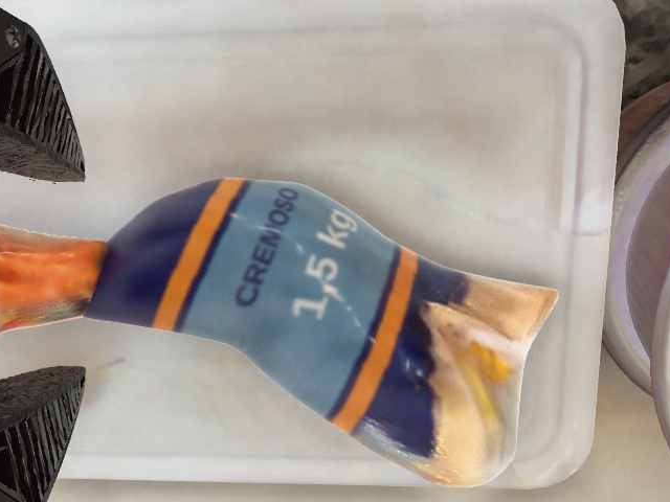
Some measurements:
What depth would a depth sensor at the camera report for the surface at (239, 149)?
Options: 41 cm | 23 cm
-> 23 cm
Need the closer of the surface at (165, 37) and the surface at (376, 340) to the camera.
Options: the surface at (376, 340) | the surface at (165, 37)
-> the surface at (376, 340)
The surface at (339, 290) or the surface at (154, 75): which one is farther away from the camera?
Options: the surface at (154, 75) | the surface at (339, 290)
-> the surface at (154, 75)
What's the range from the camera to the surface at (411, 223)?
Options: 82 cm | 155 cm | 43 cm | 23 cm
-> 23 cm
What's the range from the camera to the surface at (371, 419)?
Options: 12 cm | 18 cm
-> 18 cm
